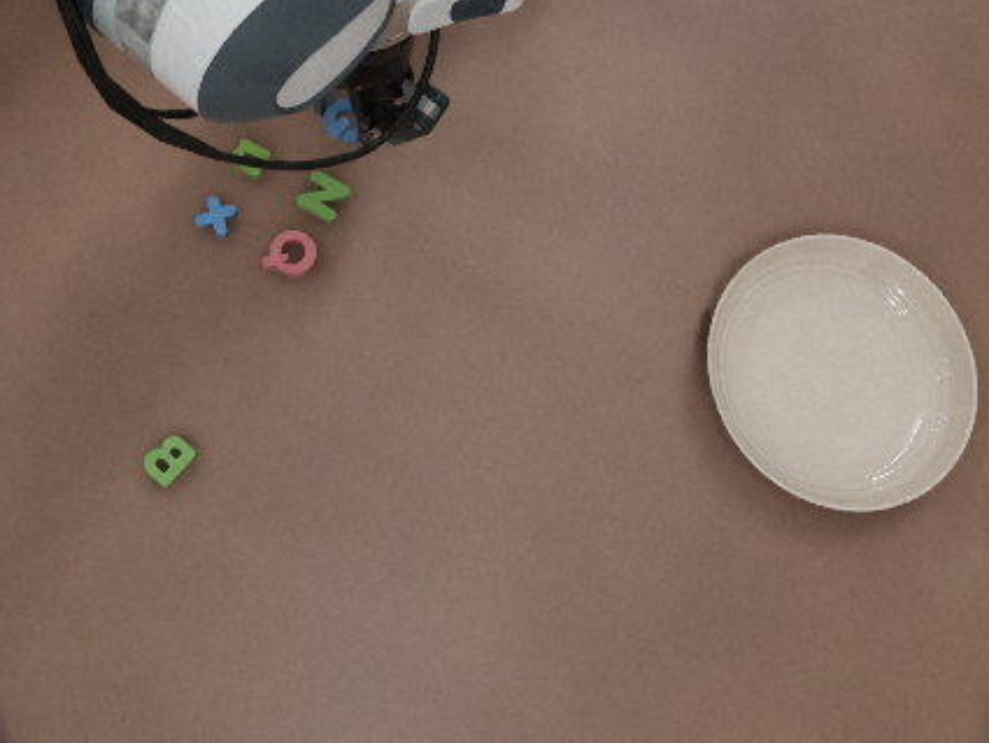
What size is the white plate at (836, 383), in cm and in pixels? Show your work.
True size ≈ 19.8 cm
Edges: (740, 270), (944, 474)
Size in pixels = √((944 − 740)² + (474 − 270)²) = 288 px
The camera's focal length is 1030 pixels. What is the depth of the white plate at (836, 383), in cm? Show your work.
Depth = focal length × true size ÷ size in pixels = 1030 × 19.8 ÷ 288 = 70.8 cm
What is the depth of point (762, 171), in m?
0.799
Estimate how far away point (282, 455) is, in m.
0.708
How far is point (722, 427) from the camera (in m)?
0.743
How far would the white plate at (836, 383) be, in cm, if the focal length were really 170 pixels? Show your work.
Depth = focal length × true size ÷ size in pixels = 170 × 19.8 ÷ 288 = 11.7 cm
